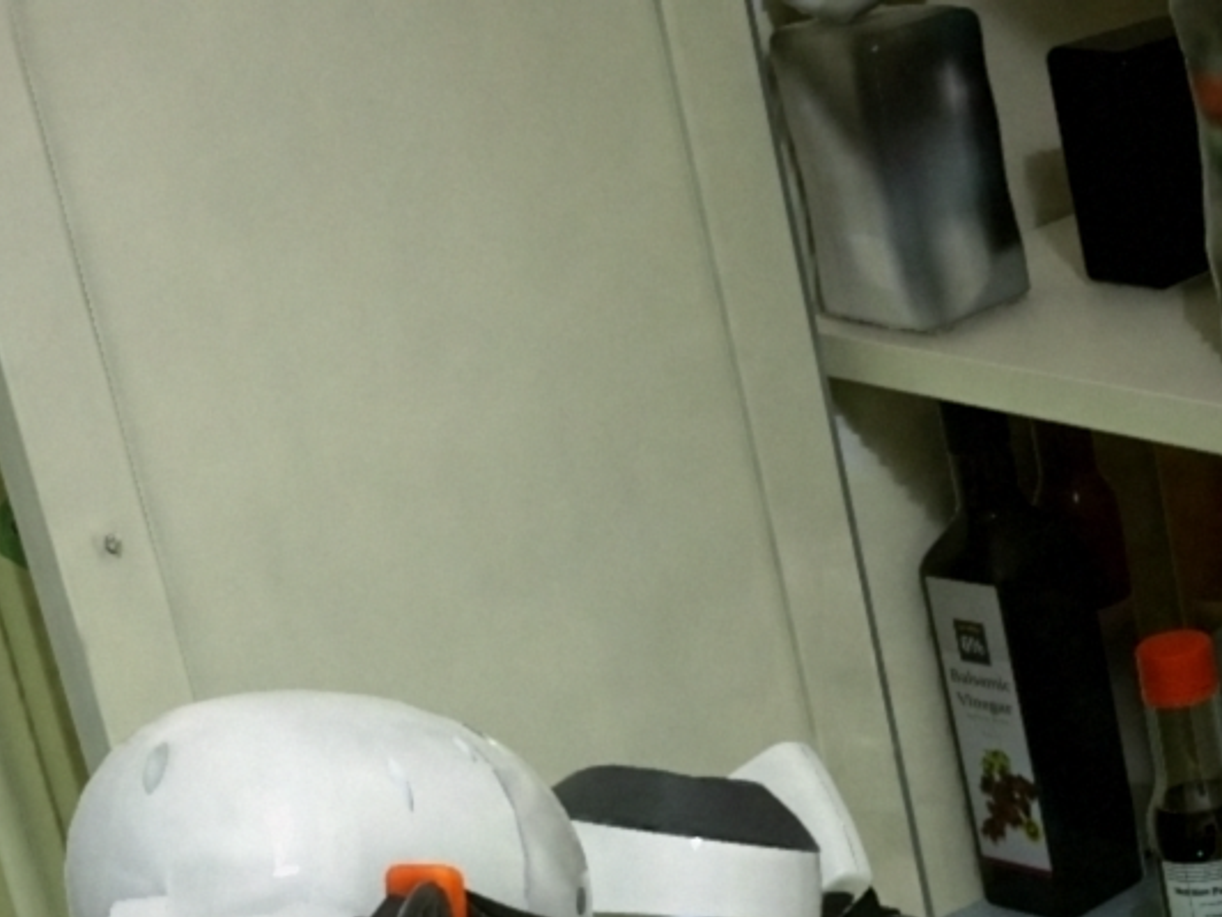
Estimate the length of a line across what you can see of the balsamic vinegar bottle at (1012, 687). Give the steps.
True size ~ 7.7 cm
Endpoints: (944, 701), (1109, 668)
Size in pixels = sqrt((1109 - 944)**2 + (701 - 668)**2) = 168 px
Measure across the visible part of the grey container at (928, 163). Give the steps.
True size ~ 9.1 cm
Endpoints: (804, 189), (1003, 148)
Size in pixels = sqrt((1003 - 804)**2 + (189 - 148)**2) = 203 px
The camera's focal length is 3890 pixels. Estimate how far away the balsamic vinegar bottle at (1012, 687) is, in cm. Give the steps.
Depth = focal length * true size / size in pixels = 3890 * 7.7 / 168 = 178.3 cm
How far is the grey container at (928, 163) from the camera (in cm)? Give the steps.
Depth = focal length * true size / size in pixels = 3890 * 9.1 / 203 = 174.4 cm
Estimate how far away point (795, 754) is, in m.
1.443
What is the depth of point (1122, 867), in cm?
182.2
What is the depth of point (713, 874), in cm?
131.9
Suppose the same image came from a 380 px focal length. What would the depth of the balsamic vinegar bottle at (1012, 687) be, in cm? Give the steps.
Depth = focal length * true size / size in pixels = 380 * 7.7 / 168 = 17.4 cm
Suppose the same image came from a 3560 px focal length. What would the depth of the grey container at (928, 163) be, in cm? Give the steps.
Depth = focal length * true size / size in pixels = 3560 * 9.1 / 203 = 159.6 cm
